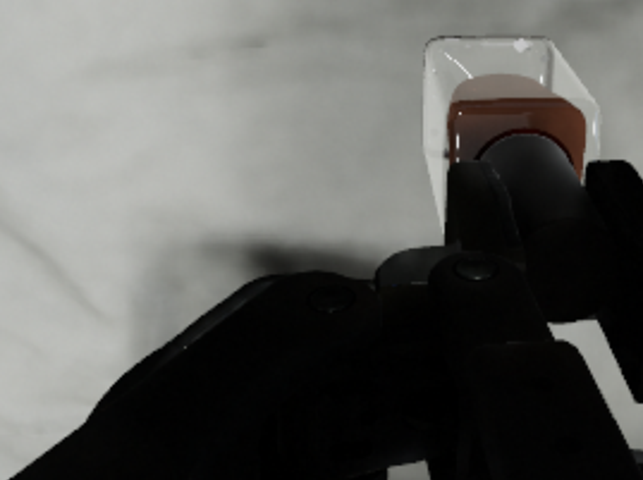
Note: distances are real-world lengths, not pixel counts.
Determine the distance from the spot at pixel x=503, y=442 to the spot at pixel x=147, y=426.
1.3 inches
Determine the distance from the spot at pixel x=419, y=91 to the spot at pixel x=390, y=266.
6.6 inches
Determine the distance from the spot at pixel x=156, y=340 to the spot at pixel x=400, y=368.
8.8 inches
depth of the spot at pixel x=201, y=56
11.4 inches
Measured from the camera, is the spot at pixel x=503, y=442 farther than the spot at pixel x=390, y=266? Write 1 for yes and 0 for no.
0
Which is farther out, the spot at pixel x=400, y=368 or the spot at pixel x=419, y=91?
the spot at pixel x=419, y=91
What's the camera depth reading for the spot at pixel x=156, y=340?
13.3 inches
